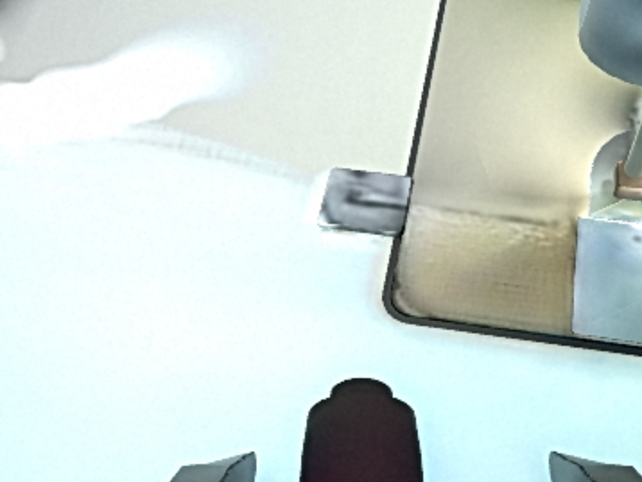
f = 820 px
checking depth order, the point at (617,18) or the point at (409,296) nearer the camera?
the point at (617,18)
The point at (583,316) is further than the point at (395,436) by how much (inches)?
approx. 2.0 in
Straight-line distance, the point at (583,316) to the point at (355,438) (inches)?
approx. 3.9 in
